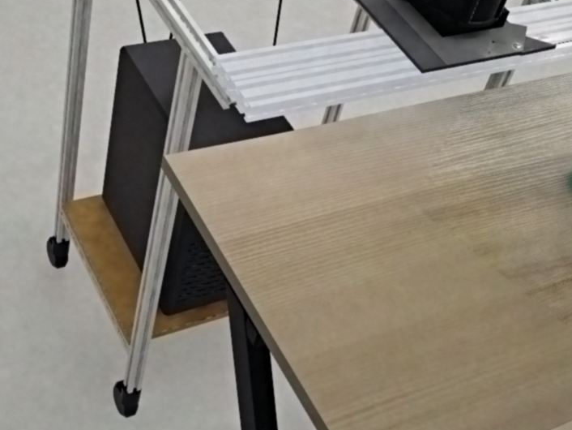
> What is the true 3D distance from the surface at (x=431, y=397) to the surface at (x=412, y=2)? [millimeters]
508mm.
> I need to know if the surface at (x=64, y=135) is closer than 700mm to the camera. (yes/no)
No.
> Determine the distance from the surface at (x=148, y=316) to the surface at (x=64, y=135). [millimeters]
313mm.
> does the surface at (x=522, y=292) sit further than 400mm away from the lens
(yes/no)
Yes.
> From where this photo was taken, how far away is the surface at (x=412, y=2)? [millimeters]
1080mm.
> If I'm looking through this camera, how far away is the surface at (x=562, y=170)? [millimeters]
945mm.
